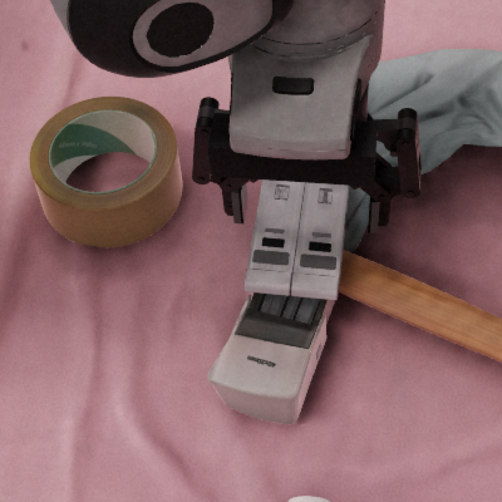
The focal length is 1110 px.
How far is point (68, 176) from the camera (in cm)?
86.1
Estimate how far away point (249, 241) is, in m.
0.816
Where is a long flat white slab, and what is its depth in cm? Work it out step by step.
Position in the image: (293, 240)
Edges: (253, 234), (343, 243)
Size in the image = √((343 − 253)² + (243 − 234)²) = 90 px
Actual size ≈ 6.1 cm
Depth = focal length × actual size ÷ size in the image = 1110 × 6.1 ÷ 90 = 75.2 cm
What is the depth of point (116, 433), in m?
0.734
